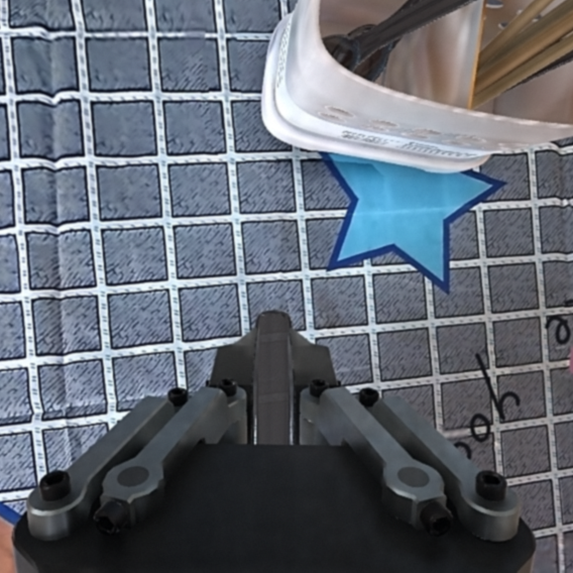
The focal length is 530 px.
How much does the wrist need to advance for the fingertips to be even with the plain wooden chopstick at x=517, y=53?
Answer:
9.4 centimetres
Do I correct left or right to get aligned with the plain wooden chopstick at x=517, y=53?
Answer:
right
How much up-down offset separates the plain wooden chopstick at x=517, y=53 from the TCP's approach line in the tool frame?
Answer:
up by 11.5 centimetres
